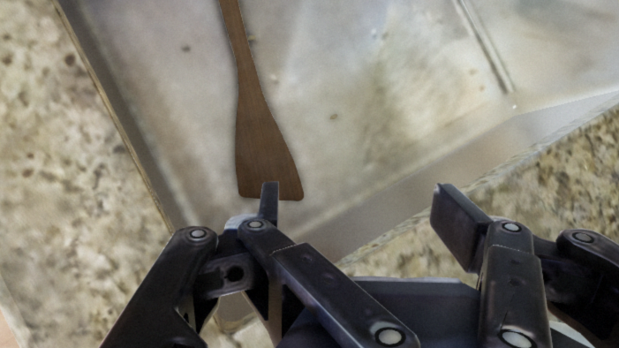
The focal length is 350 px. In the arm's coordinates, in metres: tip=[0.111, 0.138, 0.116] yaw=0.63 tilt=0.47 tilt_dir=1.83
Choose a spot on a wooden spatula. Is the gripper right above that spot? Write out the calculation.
Wooden spatula: pixel (264, 134)
Going straight down, the gripper lands at: (276, 190)
Error right in the picture: about -0.015 m
Error up in the picture: about 0.059 m
Picture right, in the arm's axes = (cos(yaw), sin(yaw)) = (cos(0.63), sin(0.63)) = (0.808, 0.589)
Picture up, in the arm's axes = (-sin(yaw), cos(yaw)) = (-0.589, 0.808)
Move = error right * picture right + error up * picture up = -0.015 * (0.808, 0.589) + 0.059 * (-0.589, 0.808) = (-0.047, 0.039) m
Goal = tip + move = (0.111, 0.138) + (-0.047, 0.039) = (0.064, 0.177) m
Distance to move = sqrt((-0.047)^2 + 0.039^2) = 0.061 m
Lined up (within 0.02 m)? 0.061 >= 0.02, so no
